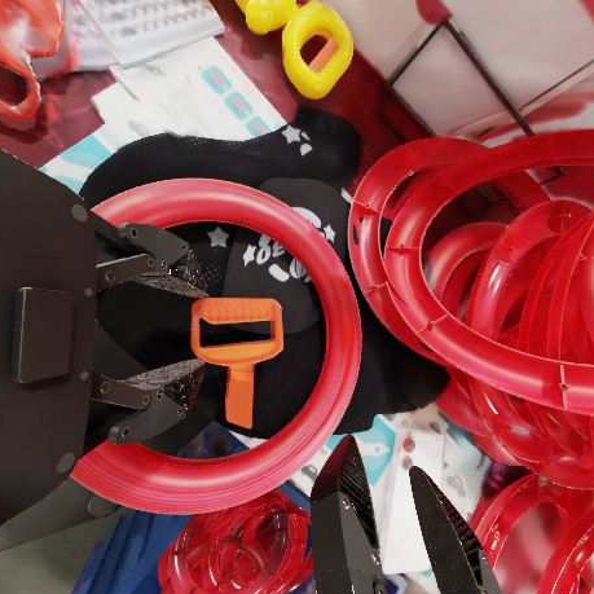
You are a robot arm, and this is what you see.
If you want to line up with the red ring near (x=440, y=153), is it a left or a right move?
Right.
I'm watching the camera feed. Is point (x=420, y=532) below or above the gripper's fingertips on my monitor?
Below.
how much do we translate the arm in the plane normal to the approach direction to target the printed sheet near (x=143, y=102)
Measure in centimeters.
7.8 cm left, 22.5 cm up.
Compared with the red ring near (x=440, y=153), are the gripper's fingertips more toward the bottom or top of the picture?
Bottom.
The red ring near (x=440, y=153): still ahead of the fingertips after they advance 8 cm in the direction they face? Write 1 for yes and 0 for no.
1
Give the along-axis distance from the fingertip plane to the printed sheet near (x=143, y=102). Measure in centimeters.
Approx. 1.7 cm.
